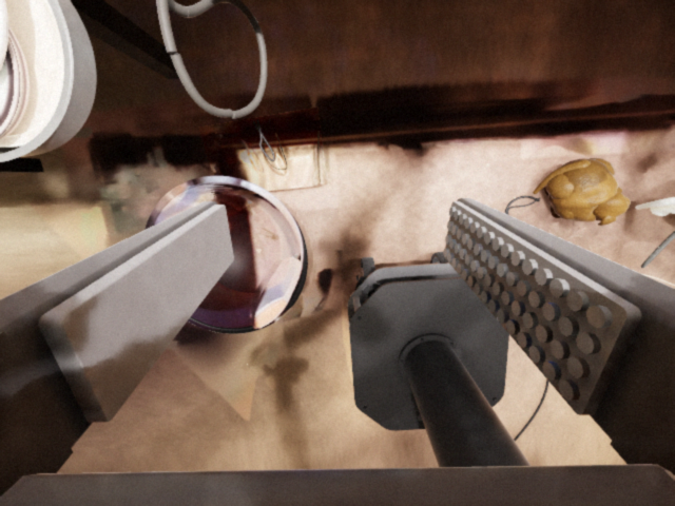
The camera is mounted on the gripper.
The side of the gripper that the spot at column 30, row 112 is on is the left.
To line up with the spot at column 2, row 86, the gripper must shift left.
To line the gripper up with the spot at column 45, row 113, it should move twenty-four centimetres left and four centimetres up.
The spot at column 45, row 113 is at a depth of twenty-four centimetres.
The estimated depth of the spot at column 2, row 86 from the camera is twenty-two centimetres.
